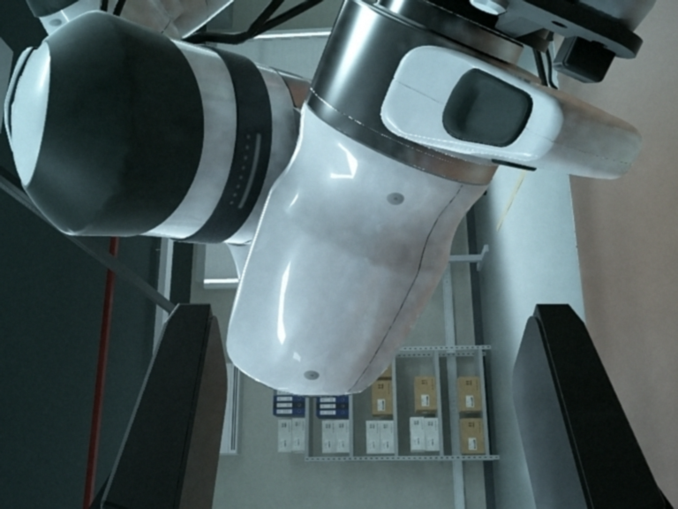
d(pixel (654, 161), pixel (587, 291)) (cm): 26
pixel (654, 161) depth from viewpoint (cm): 63
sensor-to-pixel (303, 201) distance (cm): 28
